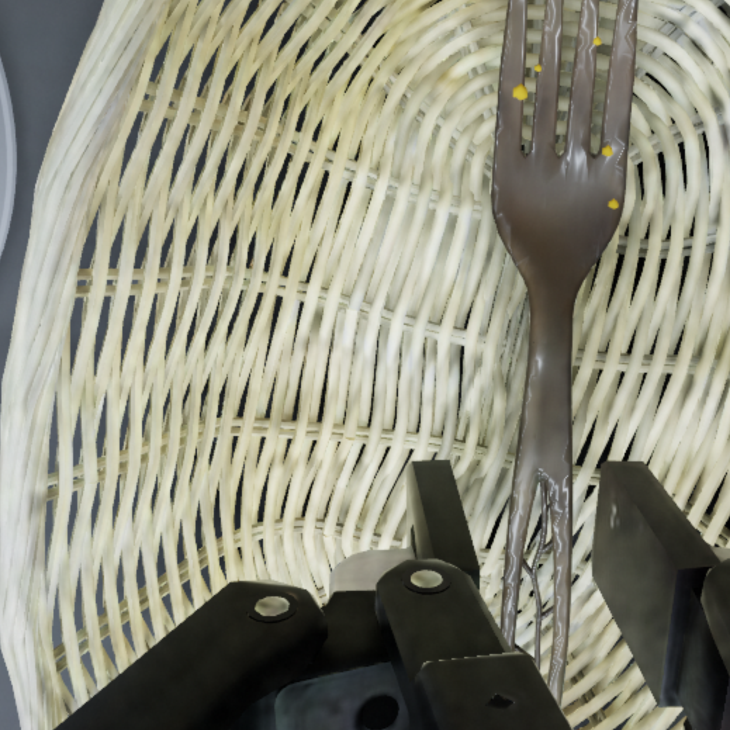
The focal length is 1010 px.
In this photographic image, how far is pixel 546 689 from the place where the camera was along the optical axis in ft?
0.30

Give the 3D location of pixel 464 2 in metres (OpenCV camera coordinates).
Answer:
(0.018, -0.064, 0.180)

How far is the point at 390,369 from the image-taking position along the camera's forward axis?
20.0 centimetres

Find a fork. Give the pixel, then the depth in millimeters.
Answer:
(553,221), 183 millimeters

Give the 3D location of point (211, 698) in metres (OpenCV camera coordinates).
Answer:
(-0.015, 0.032, 0.097)

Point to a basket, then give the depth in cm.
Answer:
(421, 203), 19.1 cm

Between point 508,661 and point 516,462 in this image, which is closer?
point 508,661

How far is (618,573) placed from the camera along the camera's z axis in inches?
6.05

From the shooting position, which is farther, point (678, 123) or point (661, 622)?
point (678, 123)

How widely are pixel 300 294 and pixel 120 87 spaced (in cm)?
6.4

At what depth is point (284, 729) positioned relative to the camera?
110mm

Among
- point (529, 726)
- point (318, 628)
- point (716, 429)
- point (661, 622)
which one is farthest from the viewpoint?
point (716, 429)

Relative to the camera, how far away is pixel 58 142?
143 millimetres

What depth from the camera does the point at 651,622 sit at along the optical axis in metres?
0.14

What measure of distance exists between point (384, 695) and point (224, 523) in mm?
94

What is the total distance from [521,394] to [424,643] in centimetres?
10.2

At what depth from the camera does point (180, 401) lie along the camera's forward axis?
7.15 inches

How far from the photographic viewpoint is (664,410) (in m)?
0.20

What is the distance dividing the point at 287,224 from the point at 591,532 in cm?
9.1
